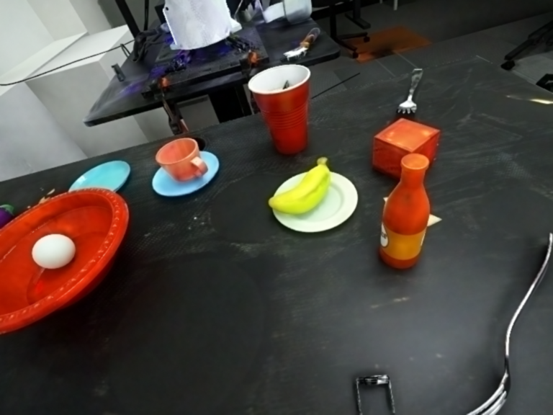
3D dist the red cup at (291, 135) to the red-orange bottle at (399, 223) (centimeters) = 21.2
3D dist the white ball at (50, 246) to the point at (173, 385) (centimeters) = 21.6
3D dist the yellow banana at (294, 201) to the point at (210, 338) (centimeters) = 15.2
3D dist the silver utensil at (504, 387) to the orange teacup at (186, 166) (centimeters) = 36.7
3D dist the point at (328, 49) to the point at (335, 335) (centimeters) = 60.5
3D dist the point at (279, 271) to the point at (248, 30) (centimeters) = 79.4
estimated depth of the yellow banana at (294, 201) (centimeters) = 29.9
